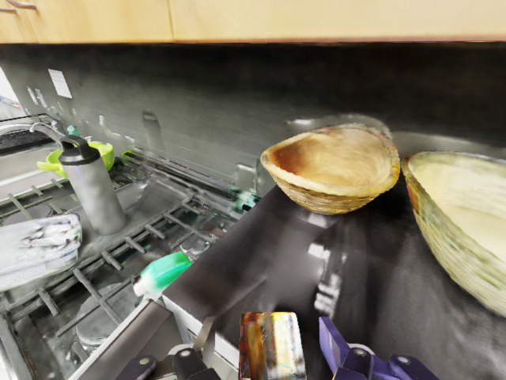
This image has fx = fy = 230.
You're looking through the wrist camera. How would you move to aim straight at the brown wicker basket located at column 308, row 163? A rough figure will do. right: 9 centimeters, up: 16 centimeters
Is the target, pixel column 484, row 111, left or right of where the fingers are? right
How far forward, along the gripper's axis, is the brown wicker basket located at column 308, row 163 from the tips of the jaws? A rough figure will do. 21 centimeters
Which direction, left or right, aligns the end effector with pixel column 84, row 5? left
sideways and vertical correction to aim the gripper at pixel column 411, row 108? A rough figure will do. right: 26 centimeters, up: 26 centimeters
Estimate the distance from the camera to pixel column 411, row 108. A rough figure will do. 38 centimeters
Which direction, up or down in its own view, must the hand go to point right at pixel column 84, row 5? up
